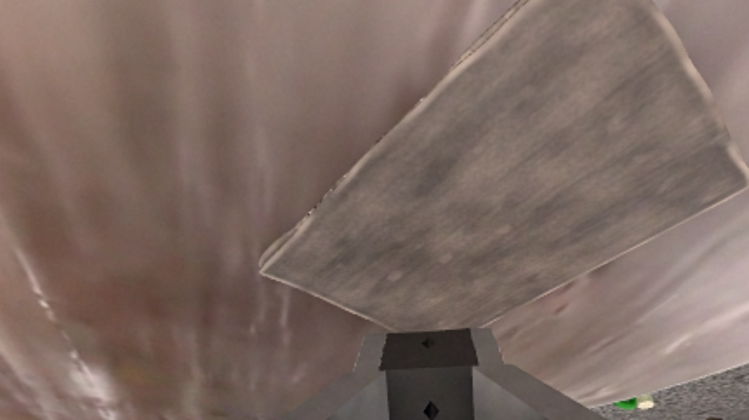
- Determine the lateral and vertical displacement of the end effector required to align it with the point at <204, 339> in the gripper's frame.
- 3.3 in left / 0.8 in down
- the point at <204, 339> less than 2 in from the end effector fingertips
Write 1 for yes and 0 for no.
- 0
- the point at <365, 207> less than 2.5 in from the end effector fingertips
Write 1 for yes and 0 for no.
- 1
